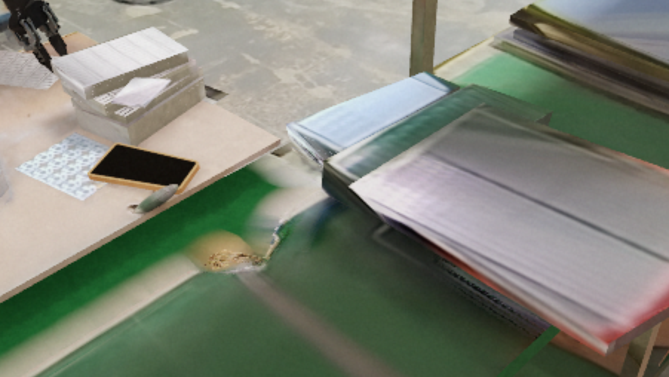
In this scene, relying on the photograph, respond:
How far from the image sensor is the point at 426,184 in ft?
3.754

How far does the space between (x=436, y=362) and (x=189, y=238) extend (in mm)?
434

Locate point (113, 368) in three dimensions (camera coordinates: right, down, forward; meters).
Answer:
(-0.281, 0.229, 0.997)

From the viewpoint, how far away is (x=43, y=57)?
1.441m

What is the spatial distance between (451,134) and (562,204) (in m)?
0.229

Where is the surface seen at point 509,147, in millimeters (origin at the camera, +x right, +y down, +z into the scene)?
(274, -64, 1217)

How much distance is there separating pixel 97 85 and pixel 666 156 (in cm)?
96.8

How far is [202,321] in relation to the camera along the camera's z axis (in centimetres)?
105.9

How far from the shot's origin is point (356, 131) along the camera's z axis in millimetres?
1326

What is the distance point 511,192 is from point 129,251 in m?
0.572

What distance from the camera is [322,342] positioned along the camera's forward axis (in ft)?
3.361

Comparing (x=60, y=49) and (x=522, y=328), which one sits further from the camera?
(x=60, y=49)

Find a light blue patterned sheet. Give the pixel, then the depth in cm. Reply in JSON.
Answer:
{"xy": [63, 156], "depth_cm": 127.7}

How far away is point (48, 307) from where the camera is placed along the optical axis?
1.086 metres

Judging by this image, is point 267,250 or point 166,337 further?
point 267,250

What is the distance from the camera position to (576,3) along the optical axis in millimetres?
1651

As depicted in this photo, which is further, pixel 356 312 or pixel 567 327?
pixel 356 312

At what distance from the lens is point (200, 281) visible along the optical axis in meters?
1.122

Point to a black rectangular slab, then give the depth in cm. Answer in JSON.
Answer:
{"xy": [162, 169], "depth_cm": 122.5}

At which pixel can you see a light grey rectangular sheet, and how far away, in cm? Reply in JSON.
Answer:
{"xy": [3, 66], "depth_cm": 152.6}
